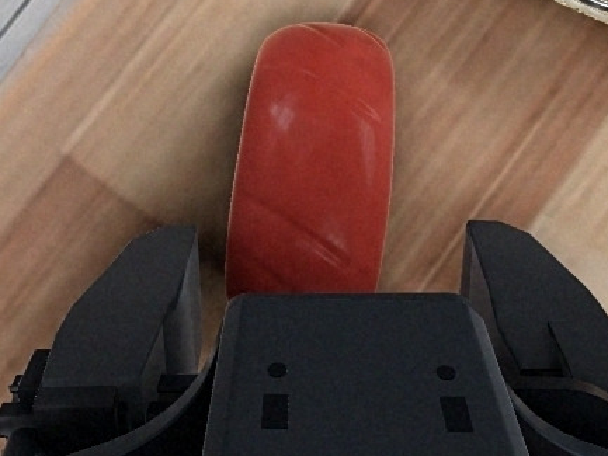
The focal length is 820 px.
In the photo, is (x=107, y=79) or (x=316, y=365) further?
(x=107, y=79)

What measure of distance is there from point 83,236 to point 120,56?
40 millimetres

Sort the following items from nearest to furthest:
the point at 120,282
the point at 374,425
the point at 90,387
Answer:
1. the point at 374,425
2. the point at 90,387
3. the point at 120,282

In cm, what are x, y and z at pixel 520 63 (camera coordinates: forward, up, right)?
(18.0, 3.6, 4.8)

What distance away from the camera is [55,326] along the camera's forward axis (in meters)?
0.172

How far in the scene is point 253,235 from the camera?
148 mm

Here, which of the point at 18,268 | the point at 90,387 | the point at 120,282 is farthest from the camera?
the point at 18,268

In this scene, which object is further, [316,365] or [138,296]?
[138,296]

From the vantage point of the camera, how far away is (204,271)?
0.174 m

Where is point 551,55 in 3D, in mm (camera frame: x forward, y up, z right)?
(180, 38, 55)

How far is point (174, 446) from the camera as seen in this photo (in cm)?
9.6

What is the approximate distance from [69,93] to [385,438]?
130 mm

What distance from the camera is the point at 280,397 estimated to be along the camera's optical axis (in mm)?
74

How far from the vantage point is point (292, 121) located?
147 mm

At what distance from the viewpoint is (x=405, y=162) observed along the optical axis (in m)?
0.177

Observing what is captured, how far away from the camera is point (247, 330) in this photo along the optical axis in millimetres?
82

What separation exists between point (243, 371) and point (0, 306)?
0.364 feet

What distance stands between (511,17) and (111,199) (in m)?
0.096

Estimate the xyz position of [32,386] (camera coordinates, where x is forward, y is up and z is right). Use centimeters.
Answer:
(11.9, -2.3, -3.9)

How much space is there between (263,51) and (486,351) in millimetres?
92

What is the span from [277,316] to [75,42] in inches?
4.51

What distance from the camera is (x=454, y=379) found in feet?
0.251

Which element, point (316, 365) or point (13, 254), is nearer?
point (316, 365)
